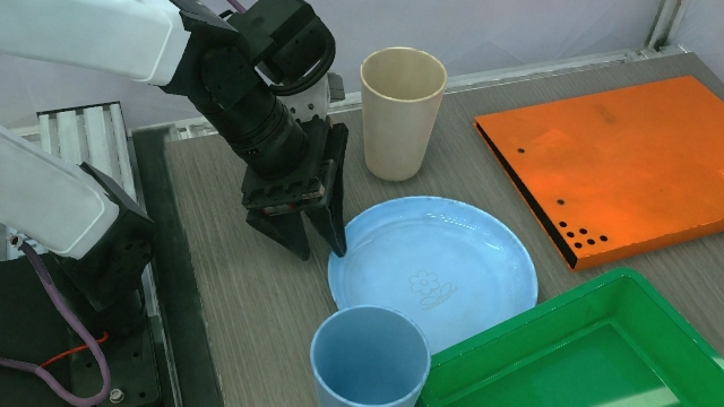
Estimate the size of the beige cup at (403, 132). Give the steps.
True size: about 14.1 cm
Edge pixels: (403, 47), (403, 179)
Size in the image = 179 - 47 = 132 px
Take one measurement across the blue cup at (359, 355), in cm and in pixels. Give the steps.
True size: about 8.8 cm
Edge pixels: (310, 355), (431, 355)
Size in the image = 431 - 310 = 121 px
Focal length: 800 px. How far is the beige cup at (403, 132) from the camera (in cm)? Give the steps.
Depth = focal length * true size / size in the image = 800 * 14.1 / 132 = 85.5 cm
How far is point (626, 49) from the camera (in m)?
1.135
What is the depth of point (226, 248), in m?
0.806
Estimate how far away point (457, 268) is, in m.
0.800
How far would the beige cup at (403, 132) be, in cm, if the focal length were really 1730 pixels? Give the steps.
Depth = focal length * true size / size in the image = 1730 * 14.1 / 132 = 184.8 cm
